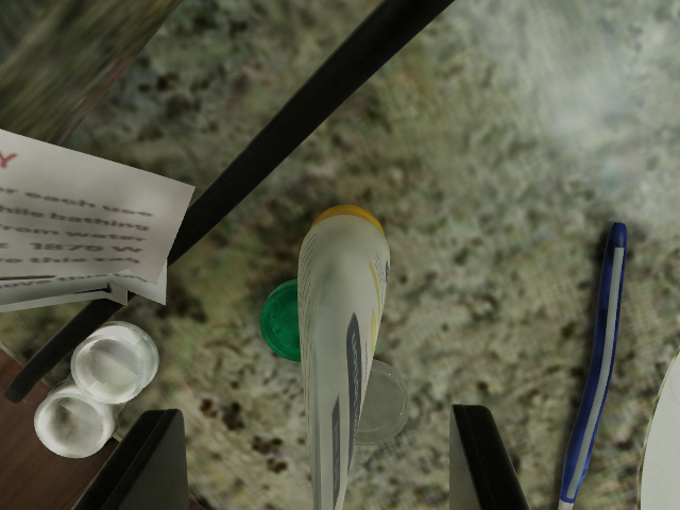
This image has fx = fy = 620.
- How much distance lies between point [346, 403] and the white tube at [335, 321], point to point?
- About 1.9 cm
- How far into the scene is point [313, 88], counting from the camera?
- About 11.8 cm
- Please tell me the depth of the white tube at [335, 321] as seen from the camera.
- About 10.6 cm
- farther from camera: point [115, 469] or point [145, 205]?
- Point [145, 205]
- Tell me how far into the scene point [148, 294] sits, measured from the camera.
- About 17.9 cm
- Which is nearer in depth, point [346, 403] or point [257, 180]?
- Point [346, 403]
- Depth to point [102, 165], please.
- About 14.3 cm
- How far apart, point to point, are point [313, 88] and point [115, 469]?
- About 7.4 cm
